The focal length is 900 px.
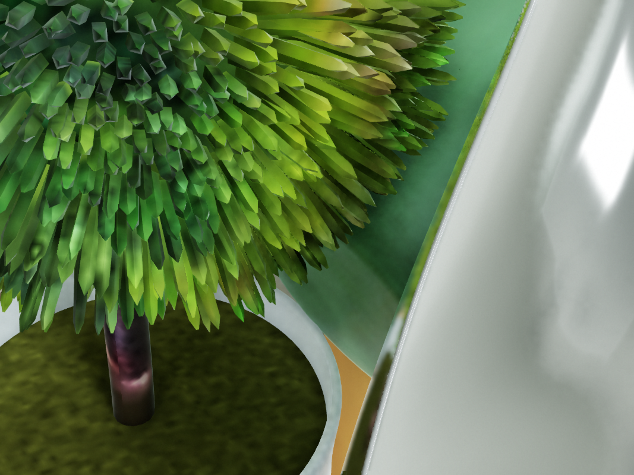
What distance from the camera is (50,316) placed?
0.14m

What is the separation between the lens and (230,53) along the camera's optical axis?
4.95 inches

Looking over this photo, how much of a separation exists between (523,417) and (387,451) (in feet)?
0.11

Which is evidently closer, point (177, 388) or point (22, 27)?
point (22, 27)

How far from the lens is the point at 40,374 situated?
0.739ft

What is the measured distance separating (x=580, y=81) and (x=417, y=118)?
39mm

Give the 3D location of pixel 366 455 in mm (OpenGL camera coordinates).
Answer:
(6, -27, -113)

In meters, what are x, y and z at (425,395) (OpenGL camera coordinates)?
(0.019, -0.027, -0.157)

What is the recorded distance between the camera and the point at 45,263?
14.1 cm

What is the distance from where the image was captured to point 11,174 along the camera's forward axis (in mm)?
128

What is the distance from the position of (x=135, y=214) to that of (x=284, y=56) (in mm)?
33

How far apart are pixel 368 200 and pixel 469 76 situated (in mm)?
47

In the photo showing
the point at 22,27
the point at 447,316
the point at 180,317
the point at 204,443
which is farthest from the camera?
the point at 180,317

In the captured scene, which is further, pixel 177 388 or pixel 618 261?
pixel 177 388

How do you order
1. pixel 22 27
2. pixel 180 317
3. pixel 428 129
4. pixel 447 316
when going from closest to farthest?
pixel 22 27, pixel 447 316, pixel 428 129, pixel 180 317

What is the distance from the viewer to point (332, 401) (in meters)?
0.21

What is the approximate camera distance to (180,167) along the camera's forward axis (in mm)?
134

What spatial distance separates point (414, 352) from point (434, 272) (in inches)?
0.69

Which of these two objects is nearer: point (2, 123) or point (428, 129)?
point (2, 123)

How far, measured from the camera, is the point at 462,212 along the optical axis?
12.9cm

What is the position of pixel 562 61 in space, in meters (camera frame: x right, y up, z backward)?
(0.035, 0.025, -0.129)

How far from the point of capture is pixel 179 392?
0.731 ft

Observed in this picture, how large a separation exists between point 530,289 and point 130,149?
0.07m
